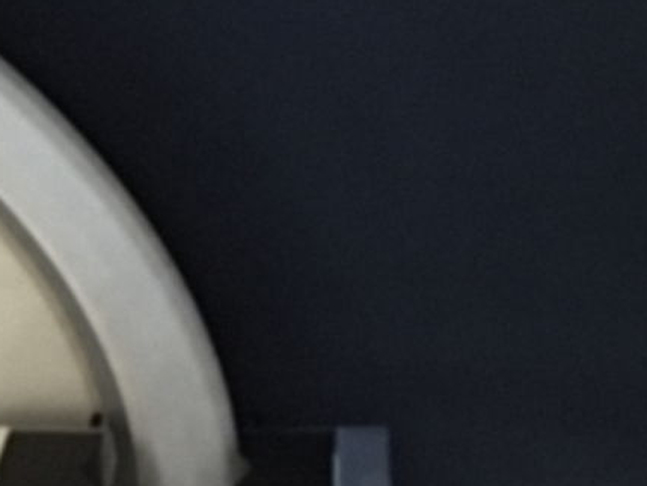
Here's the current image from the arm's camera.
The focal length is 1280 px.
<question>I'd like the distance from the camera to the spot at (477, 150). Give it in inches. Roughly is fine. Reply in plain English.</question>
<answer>Estimated at 5 inches.</answer>
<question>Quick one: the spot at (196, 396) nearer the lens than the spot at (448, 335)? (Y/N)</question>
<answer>Y</answer>
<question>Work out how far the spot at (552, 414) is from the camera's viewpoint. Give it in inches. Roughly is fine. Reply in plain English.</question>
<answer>Maybe 6 inches.</answer>
